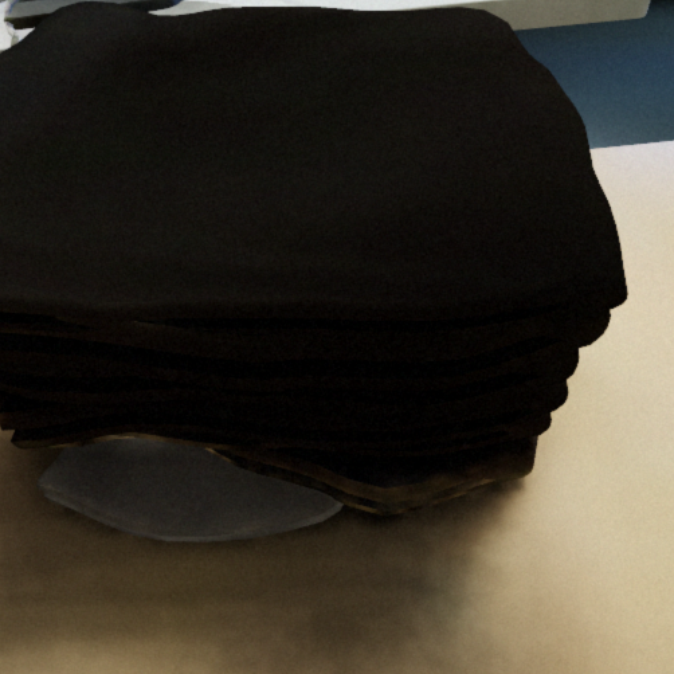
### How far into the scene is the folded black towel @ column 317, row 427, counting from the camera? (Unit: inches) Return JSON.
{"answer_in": 4.7}

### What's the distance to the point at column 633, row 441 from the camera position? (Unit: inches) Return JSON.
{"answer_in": 6.8}

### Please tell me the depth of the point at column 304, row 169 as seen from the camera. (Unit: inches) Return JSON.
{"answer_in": 4.1}

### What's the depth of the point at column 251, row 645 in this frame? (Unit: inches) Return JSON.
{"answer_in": 5.1}

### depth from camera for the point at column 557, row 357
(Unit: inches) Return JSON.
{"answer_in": 4.5}

